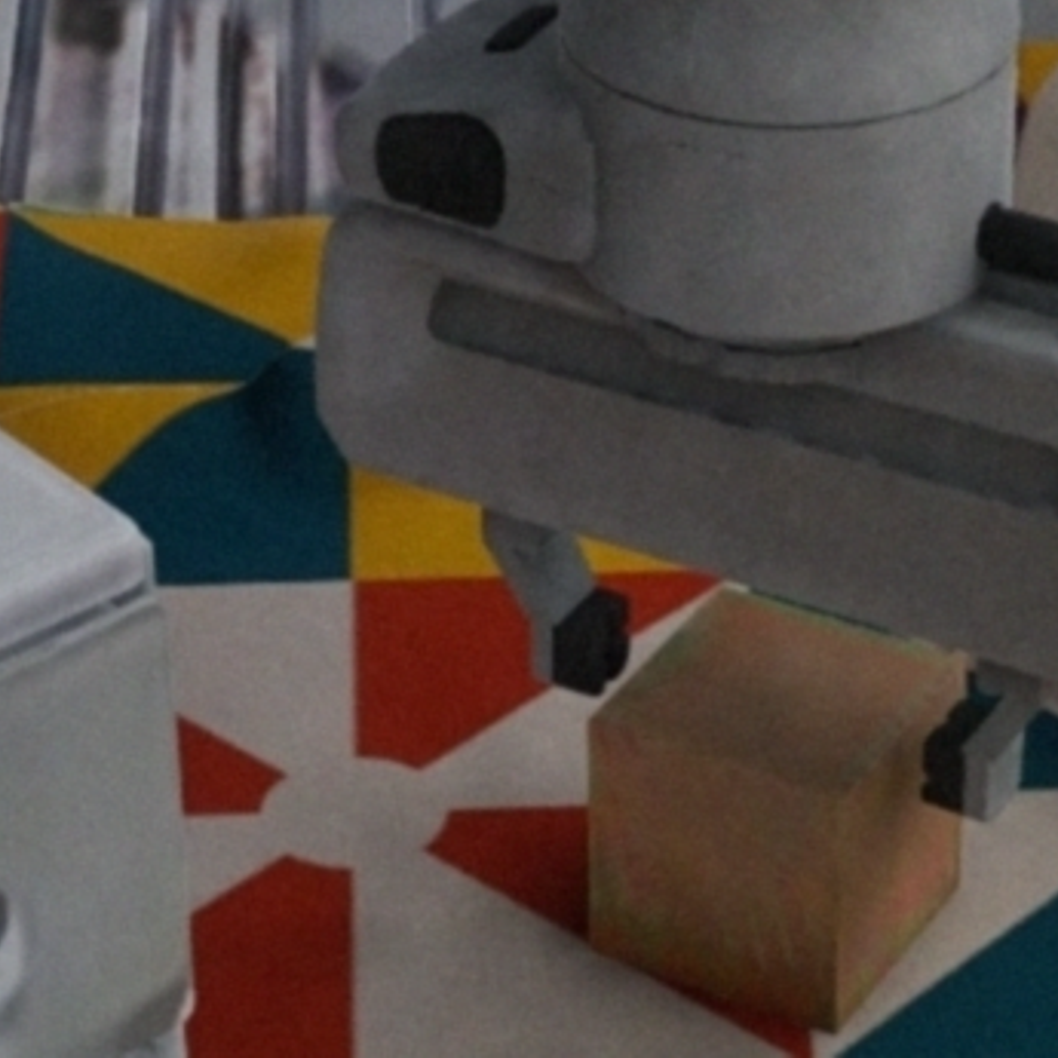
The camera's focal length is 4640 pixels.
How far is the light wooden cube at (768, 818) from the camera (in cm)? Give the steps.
Real size ~ 8.3 cm
Edge pixels: (716, 992), (829, 616)
Apparent size = sqrt((829 - 716)**2 + (992 - 616)**2) = 393 px
Depth = focal length * real size / apparent size = 4640 * 8.3 / 393 = 98.0 cm
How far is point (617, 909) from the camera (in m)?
0.984
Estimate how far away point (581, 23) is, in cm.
87.5
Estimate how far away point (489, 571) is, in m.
1.126
